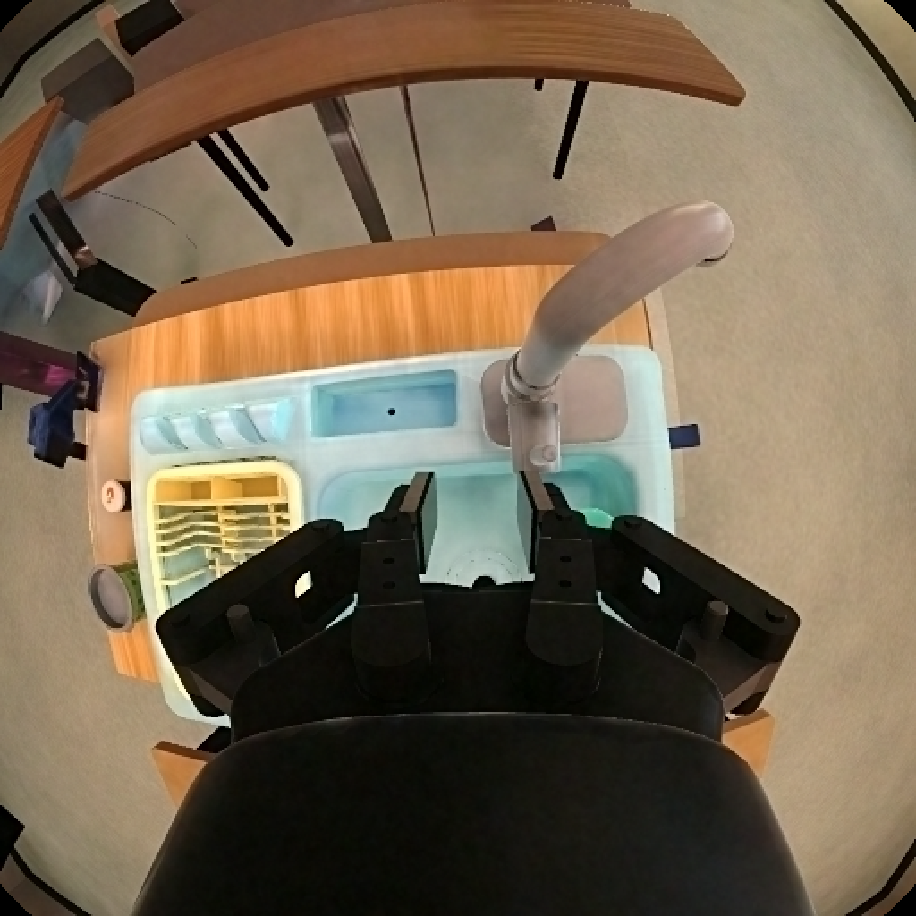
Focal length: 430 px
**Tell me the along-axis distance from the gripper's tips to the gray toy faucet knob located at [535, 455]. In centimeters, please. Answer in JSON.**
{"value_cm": 4.0}

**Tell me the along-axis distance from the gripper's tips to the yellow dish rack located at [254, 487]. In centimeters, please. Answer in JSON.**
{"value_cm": 12.8}

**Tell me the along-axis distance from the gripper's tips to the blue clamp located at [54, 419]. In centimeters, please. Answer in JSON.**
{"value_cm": 13.5}

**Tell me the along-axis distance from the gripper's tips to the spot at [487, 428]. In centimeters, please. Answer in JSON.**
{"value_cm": 9.9}

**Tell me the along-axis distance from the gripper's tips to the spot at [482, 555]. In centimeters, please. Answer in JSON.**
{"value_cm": 13.2}

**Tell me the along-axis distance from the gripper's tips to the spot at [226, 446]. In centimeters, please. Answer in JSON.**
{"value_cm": 10.2}

